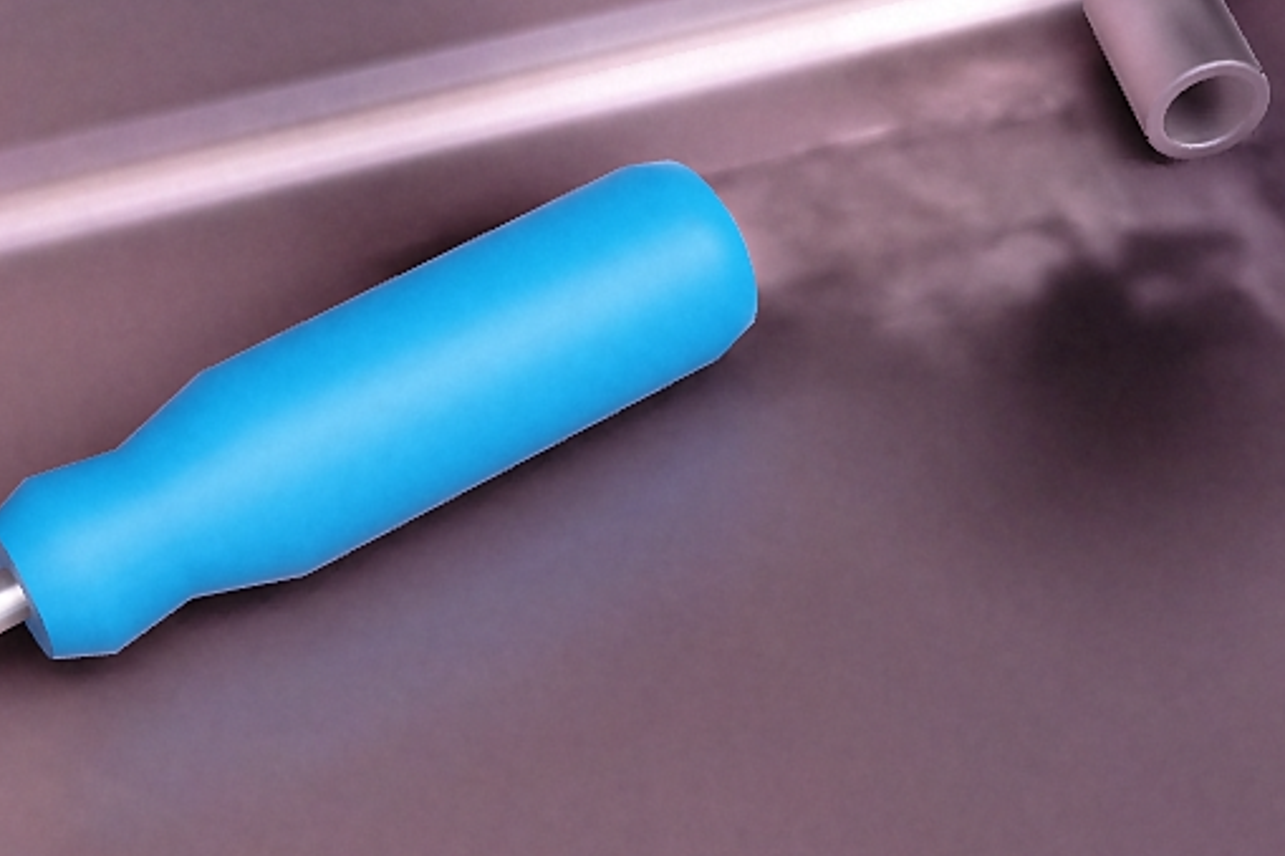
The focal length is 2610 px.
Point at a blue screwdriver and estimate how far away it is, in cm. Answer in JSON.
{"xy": [498, 344], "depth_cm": 28.3}
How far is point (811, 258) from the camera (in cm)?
32.0
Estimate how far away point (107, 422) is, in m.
0.308
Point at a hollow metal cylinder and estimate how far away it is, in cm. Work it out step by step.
Location: (1152, 41)
Edges: (1115, 77), (1233, 18)
Size in the image = sqrt((1233 - 1115)**2 + (77 - 18)**2) = 132 px
Physical size ~ 1.6 cm
Depth = focal length * physical size / size in the image = 2610 * 1.6 / 132 = 31.6 cm
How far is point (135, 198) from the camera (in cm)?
32.9
